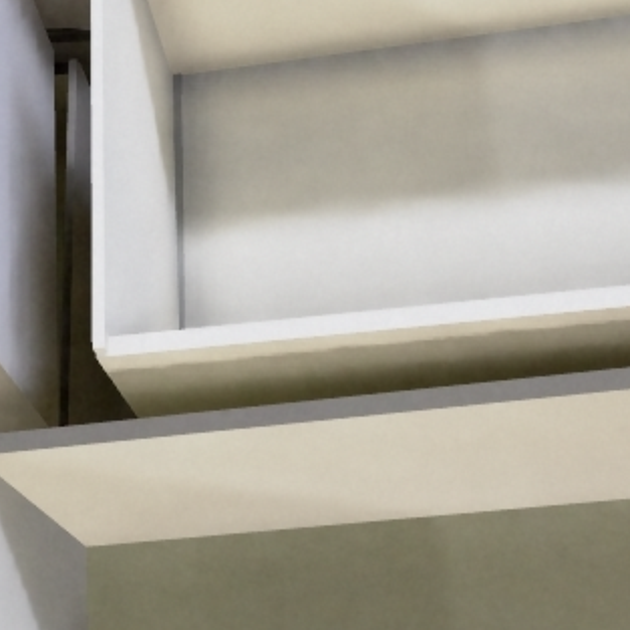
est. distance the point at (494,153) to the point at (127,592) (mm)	94
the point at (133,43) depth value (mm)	177
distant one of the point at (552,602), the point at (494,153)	point at (494,153)
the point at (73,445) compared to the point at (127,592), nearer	point at (73,445)
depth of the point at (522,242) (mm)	195
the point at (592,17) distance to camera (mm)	209
